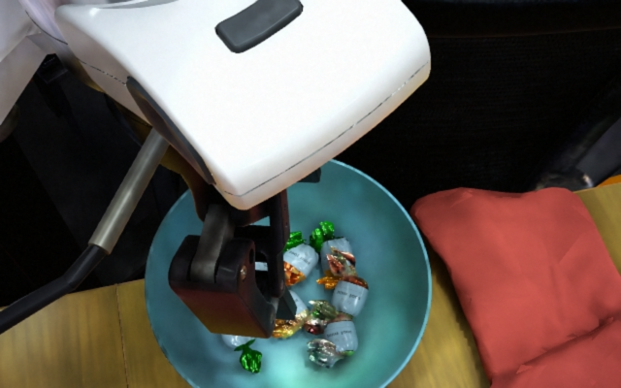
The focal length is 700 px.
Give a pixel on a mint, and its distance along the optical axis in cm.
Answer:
(346, 302), 46.6 cm

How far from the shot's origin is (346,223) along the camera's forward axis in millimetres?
487

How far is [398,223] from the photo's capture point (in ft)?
1.485

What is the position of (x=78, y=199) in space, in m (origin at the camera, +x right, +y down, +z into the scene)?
(-0.441, 0.010, 1.335)

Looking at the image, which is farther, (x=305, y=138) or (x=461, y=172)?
(x=461, y=172)

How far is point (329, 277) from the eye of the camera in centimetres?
47.7

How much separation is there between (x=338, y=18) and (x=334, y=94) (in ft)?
0.066

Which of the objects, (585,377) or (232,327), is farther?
(585,377)

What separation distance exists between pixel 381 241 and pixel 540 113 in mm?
256

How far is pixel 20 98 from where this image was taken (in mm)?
1437

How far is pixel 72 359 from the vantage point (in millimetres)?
456

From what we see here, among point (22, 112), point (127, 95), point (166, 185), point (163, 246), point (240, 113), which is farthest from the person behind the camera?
point (22, 112)

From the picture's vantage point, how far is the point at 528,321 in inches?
18.40

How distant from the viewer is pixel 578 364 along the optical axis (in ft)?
1.470

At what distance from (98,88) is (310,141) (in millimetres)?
77

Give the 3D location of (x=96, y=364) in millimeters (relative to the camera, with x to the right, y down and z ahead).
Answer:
(-138, 110, 455)

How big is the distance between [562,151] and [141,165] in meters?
0.556

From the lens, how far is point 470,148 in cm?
68.7
